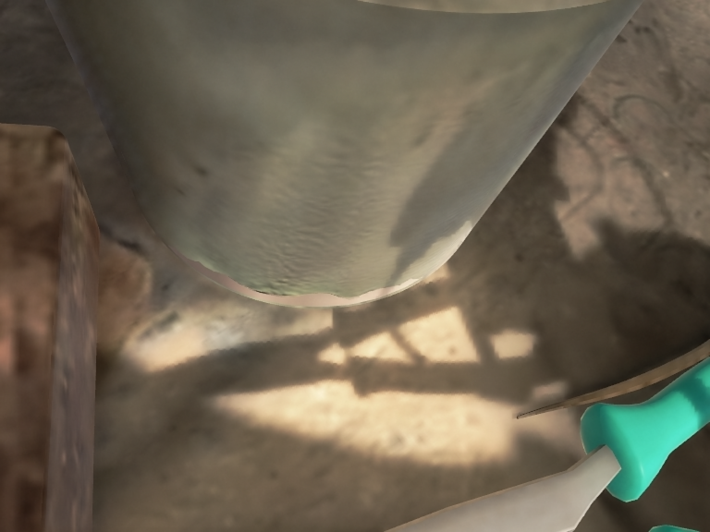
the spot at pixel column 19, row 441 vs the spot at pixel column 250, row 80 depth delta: 0.028 metres
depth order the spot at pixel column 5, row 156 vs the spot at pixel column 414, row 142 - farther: The spot at pixel column 5, row 156
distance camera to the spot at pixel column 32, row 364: 0.198 metres
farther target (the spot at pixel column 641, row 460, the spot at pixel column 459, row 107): The spot at pixel column 459, row 107
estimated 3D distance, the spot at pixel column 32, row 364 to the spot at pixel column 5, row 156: 0.083 metres
